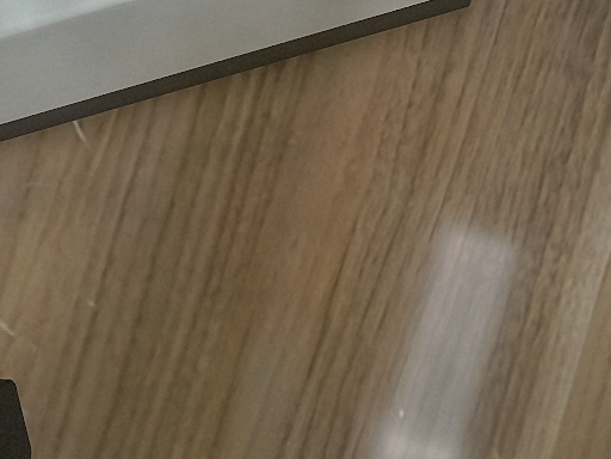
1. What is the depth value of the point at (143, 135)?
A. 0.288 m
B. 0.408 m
A
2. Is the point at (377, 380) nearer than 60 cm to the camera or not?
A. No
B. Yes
B
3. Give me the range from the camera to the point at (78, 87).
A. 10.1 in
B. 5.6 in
A
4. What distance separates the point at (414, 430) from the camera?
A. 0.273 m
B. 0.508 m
A
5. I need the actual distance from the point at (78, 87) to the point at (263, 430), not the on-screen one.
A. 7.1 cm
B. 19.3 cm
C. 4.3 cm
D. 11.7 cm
D
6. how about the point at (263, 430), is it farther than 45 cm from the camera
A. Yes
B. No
B
